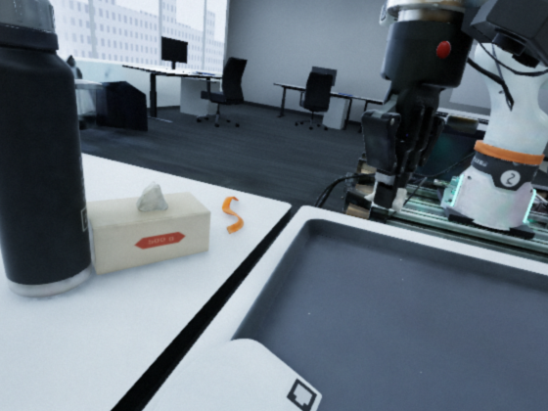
Of the black water bottle @ column 29, row 197 and the beige box @ column 146, row 235, is the latter farther from the camera?
(a) Yes
(b) No
a
What distance is the point at column 42, row 255 from the camera at?
(a) 14.8 cm
(b) 32.4 cm
(c) 21.9 cm
b
How far does the point at column 541, row 358 lie from the point of view of this shot?
(a) 19.3 cm
(b) 31.0 cm
(c) 80.3 cm
(d) 49.9 cm
b
So how far away from us is the point at column 515, row 144 in this picture?
(a) 103.2 cm
(b) 323.0 cm
(c) 58.4 cm
(d) 182.6 cm
c
How far apart, point to point, are the beige box @ column 146, row 235 and the point at column 497, row 212?
(a) 95.5 cm
(b) 65.6 cm
b
distance from camera to the point at column 46, row 263?
(a) 32.9 cm
(b) 51.9 cm
(c) 81.9 cm
a
